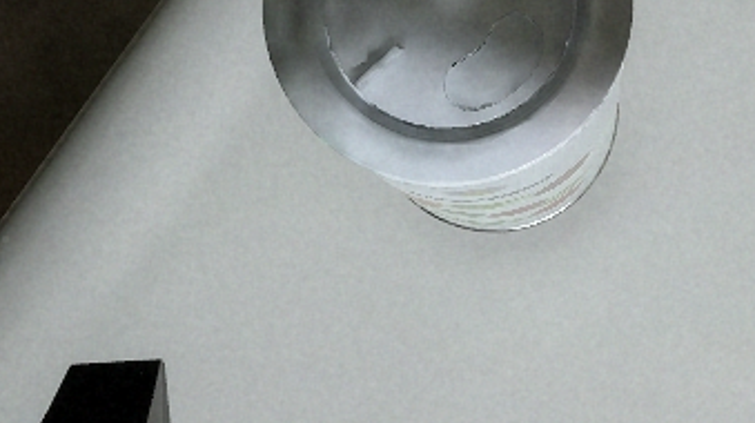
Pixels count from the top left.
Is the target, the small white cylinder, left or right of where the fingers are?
Left.

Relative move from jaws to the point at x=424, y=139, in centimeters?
Left by 1.8 cm / up by 0.1 cm / forward by 4.4 cm.

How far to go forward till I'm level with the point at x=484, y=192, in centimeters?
5.5 cm.

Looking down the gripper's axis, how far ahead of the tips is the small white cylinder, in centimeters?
5.2 cm.

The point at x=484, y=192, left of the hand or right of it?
Left.

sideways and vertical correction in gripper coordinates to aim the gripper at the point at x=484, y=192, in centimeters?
Left by 1.2 cm / down by 1.1 cm.

